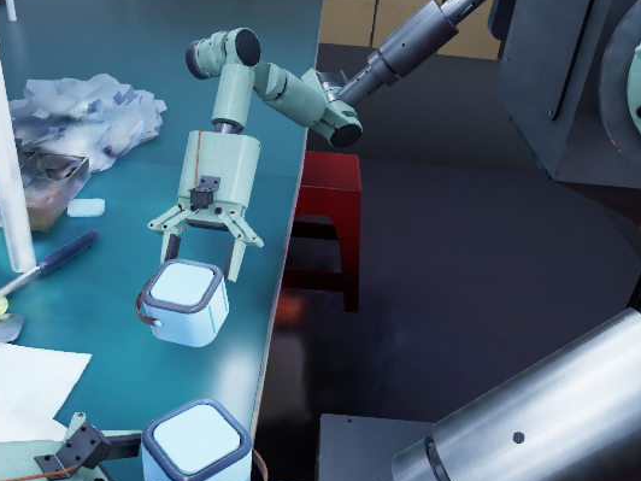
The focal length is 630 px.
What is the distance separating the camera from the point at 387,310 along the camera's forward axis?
226.8cm

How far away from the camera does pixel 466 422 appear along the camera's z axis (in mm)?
317

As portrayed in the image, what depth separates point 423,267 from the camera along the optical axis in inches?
100.00

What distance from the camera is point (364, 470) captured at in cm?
120.8

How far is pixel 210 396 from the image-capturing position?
81.7 centimetres

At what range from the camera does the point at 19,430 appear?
73.5cm

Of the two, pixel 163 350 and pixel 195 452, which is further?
pixel 163 350

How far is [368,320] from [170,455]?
167.8cm

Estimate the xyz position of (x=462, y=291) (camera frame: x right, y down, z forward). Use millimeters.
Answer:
(541, 196, 2417)

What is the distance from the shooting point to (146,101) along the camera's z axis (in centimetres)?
161.4

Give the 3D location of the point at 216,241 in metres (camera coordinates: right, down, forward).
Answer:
(-0.190, 0.003, 1.143)

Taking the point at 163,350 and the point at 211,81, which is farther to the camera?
the point at 211,81

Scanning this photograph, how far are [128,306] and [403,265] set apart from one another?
1.694 metres

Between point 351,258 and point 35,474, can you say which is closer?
point 35,474

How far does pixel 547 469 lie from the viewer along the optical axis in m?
0.288

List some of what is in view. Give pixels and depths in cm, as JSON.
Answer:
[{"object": "red stool", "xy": [328, 191], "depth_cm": 204.2}, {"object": "white sheet", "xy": [31, 379], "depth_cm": 80.9}]

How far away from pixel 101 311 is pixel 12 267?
7.38 inches

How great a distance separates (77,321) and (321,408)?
104.6cm
